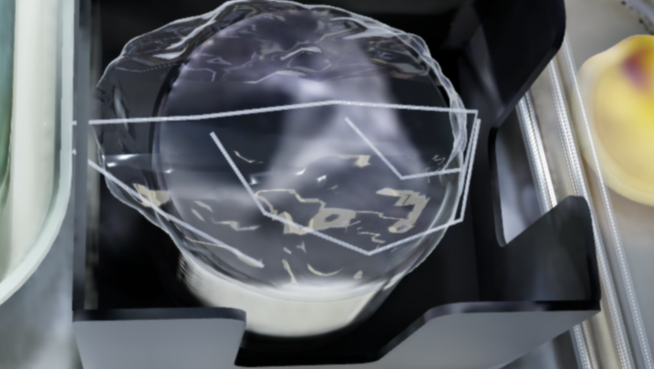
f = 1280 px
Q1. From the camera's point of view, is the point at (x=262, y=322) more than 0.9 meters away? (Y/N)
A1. N

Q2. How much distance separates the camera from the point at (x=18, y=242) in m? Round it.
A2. 0.41 meters

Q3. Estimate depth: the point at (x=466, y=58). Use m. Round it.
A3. 0.48 meters

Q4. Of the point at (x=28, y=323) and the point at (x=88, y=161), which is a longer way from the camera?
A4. The point at (x=28, y=323)

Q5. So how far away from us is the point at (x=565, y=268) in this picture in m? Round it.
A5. 0.37 meters

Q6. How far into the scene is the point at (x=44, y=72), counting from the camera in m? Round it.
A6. 0.37 meters

